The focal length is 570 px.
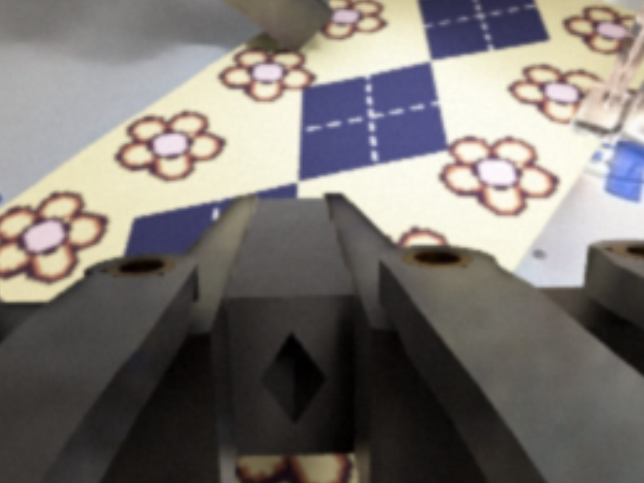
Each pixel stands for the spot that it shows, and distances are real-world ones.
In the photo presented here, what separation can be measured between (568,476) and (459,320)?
15 millimetres

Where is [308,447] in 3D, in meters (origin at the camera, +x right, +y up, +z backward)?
(-0.002, -0.023, -0.063)

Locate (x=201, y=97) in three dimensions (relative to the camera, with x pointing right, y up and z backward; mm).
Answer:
(-43, 50, -201)

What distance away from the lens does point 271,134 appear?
0.616ft

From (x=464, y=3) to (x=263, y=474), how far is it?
207 millimetres

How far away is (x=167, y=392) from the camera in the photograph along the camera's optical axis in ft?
0.152

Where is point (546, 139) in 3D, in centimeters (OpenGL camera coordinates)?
(7.0, 3.1, -18.8)

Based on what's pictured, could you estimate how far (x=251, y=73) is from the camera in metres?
0.211

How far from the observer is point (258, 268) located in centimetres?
6.9

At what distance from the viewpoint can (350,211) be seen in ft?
0.322

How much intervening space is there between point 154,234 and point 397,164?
76mm

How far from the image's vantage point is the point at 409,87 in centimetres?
20.6

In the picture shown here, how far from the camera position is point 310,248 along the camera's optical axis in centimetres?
7.8

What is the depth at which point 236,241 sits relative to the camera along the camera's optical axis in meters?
0.079

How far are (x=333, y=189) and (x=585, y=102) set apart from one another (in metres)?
0.093

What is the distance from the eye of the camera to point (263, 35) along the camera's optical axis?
229mm

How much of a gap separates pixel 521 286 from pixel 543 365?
0.013 meters

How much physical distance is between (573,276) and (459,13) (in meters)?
0.131
